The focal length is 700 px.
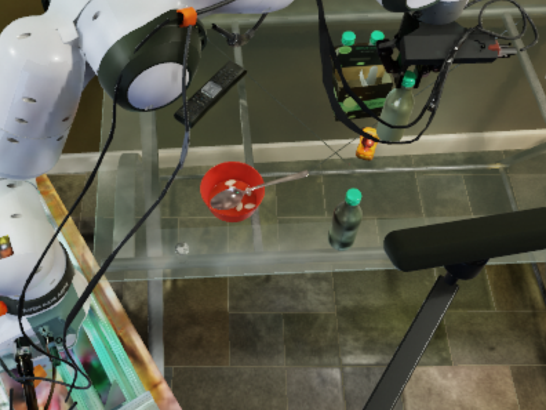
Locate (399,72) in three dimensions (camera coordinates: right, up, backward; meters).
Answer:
(0.205, 0.217, -1.140)

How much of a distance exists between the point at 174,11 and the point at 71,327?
2.111 feet

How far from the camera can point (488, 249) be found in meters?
0.68

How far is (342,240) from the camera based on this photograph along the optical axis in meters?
1.26

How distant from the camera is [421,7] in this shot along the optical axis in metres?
0.92

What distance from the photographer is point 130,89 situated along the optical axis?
2.251ft

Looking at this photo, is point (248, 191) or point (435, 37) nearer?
point (435, 37)

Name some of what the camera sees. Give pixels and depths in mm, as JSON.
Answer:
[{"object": "black remote control", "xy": [225, 83], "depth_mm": 1452}, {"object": "bottle", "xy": [339, 231], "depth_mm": 1237}, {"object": "red bowl", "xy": [235, 170], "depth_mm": 1343}]

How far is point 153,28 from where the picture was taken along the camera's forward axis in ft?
2.21

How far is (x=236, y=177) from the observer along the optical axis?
135.5 centimetres

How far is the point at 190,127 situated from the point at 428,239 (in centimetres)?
82.1

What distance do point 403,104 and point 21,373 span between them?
0.76 metres

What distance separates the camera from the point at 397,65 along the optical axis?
1.14 meters

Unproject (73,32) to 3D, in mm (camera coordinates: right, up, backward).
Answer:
(-209, 181, -707)

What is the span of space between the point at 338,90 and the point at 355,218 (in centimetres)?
29.6

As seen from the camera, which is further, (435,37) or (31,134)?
(435,37)

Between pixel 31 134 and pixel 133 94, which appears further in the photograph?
pixel 31 134

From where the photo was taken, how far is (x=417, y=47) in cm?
98.4
